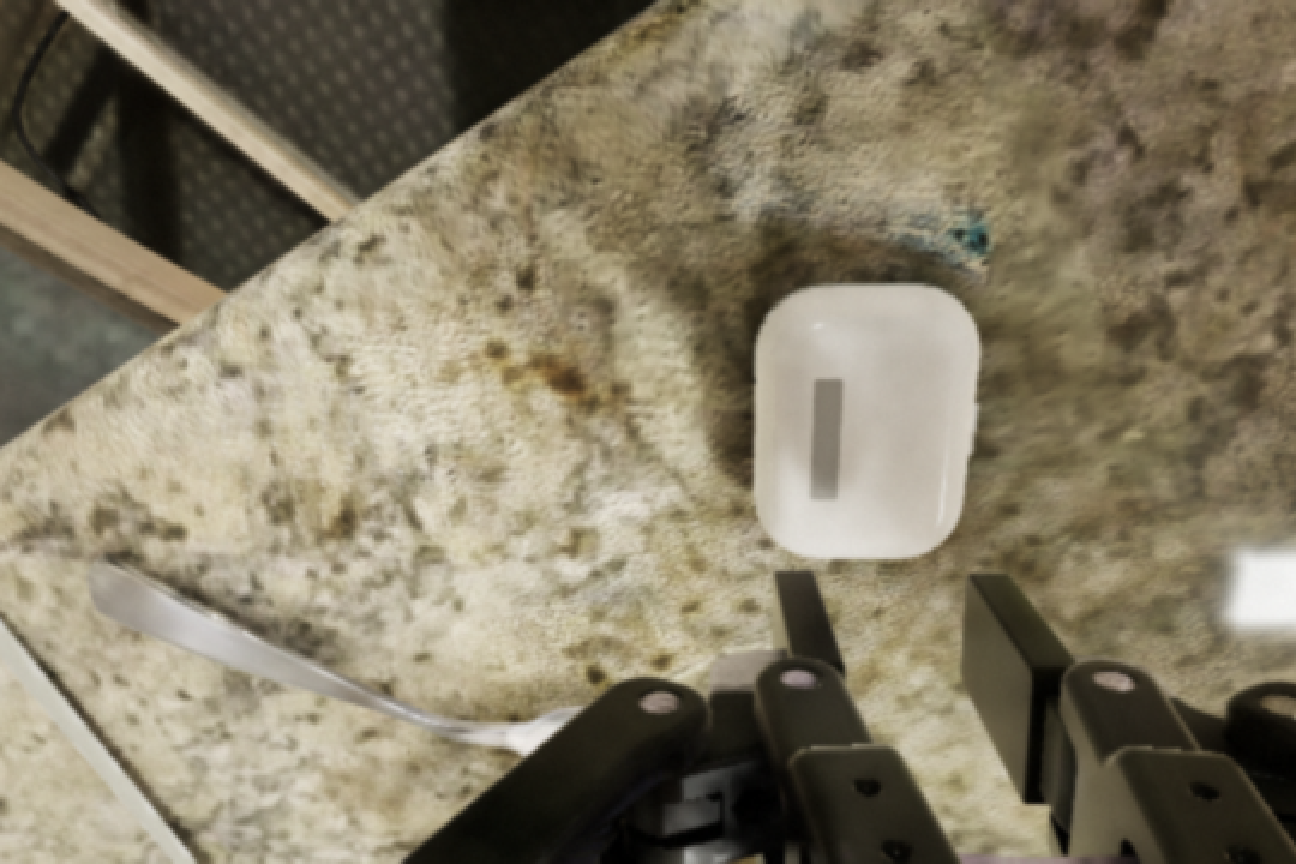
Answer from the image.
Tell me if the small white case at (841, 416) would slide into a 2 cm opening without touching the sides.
no
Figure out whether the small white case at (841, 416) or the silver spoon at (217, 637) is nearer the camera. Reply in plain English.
The small white case is closer to the camera.
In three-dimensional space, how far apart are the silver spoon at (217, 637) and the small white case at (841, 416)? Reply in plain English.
Roughly 16.0 cm.
